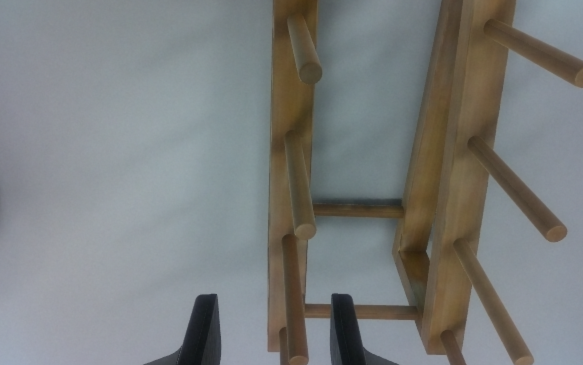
The estimated depth of the wooden plate rack at (442, 191) from the camera is 26.2 cm.
Between the point at (55, 263) and the point at (387, 59), the one that lies farther from the camera is the point at (55, 263).
Relative to the camera, the point at (127, 88) sits at a depth of 29.3 cm.
Between the point at (533, 73) and the point at (285, 215), the greater distance from the camera belongs to the point at (533, 73).
Measured from the camera, the point at (368, 126) is 31.1 cm away.
